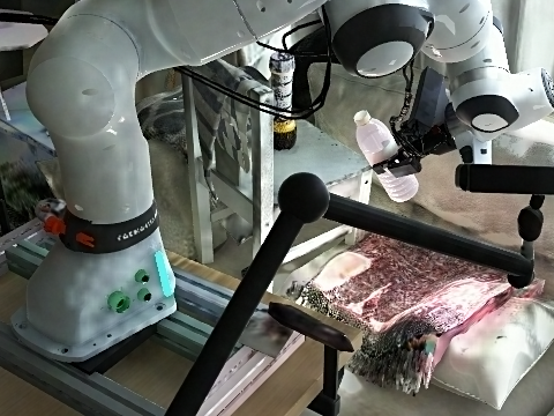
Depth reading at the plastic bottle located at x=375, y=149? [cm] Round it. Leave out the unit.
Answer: 145
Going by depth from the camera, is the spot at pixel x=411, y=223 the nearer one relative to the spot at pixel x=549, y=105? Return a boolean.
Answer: true
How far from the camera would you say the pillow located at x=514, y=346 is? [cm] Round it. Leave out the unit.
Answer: 137
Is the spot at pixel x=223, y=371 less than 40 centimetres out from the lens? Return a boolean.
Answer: false
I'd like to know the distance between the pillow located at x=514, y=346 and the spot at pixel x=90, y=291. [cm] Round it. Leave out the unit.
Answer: 76
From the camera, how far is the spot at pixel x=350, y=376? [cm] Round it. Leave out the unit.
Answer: 148
